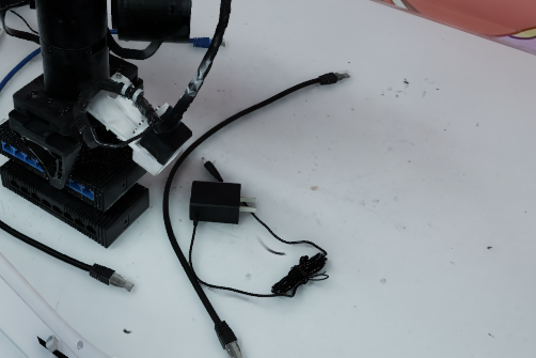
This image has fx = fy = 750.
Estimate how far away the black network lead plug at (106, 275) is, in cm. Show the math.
Real size ~ 4.4 cm
Edges: (90, 268), (134, 288)
Apparent size = sqrt((134 - 90)**2 + (288 - 268)**2) = 48 px
Distance from the camera = focal length * real size / apparent size = 750 * 4.4 / 48 = 68.8 cm
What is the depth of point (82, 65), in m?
0.624
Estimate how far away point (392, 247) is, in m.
0.723
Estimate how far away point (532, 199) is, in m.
0.775
